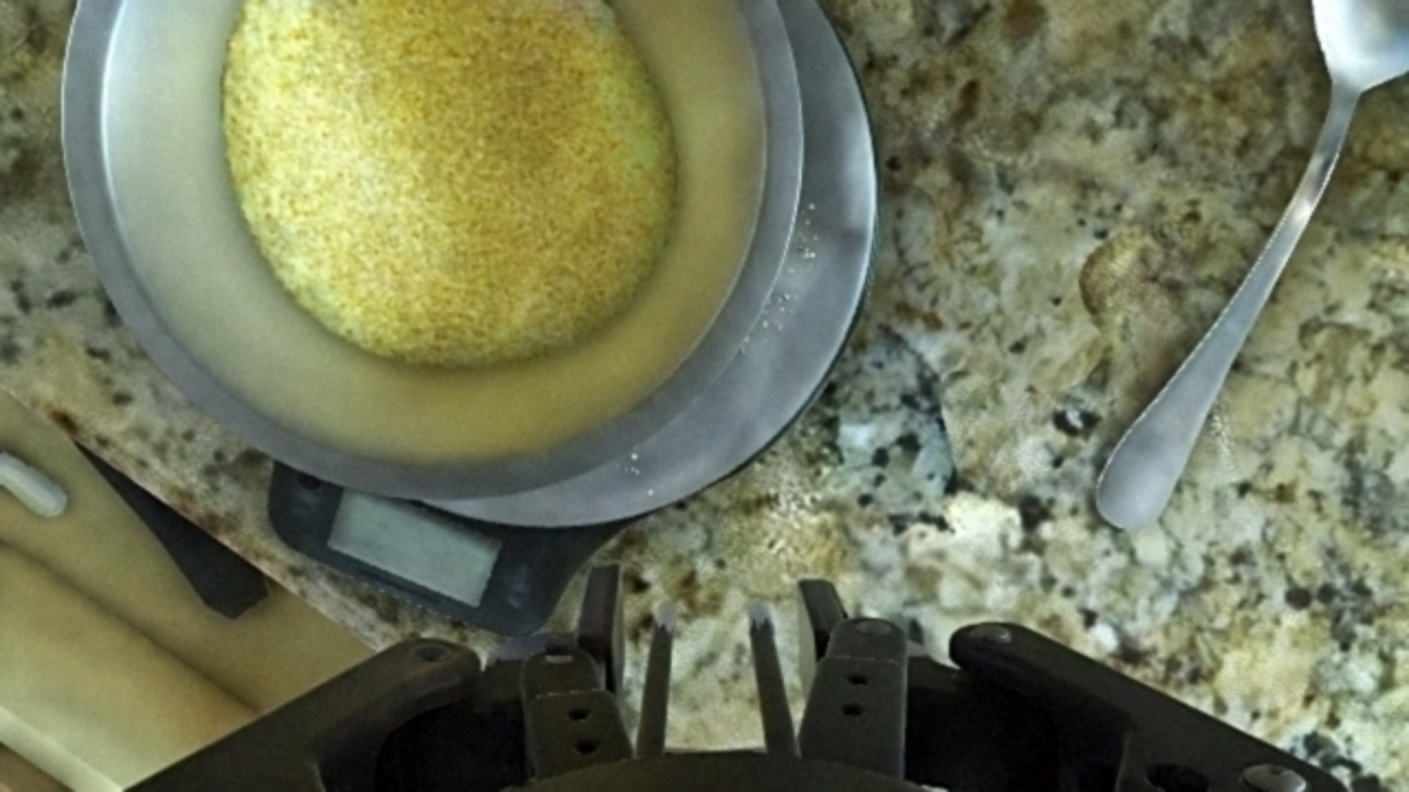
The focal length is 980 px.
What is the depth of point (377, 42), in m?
0.203
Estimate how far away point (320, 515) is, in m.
0.268
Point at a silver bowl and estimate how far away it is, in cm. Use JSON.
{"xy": [326, 405], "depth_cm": 19.7}
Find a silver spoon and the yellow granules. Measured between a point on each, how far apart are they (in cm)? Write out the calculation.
Silver spoon: pixel (1159, 452), depth ~ 27.5 cm
Yellow granules: pixel (381, 192), depth ~ 21.0 cm
Offset in the image plane ~ 20.6 cm
Depth offset = 27.5 - 21.0 = 6.5 cm
Total distance = sqrt(offset in the image plane**2 + depth offset**2) = sqrt(20.6**2 + 6.5**2) = 21.6 cm
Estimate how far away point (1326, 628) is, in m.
0.284
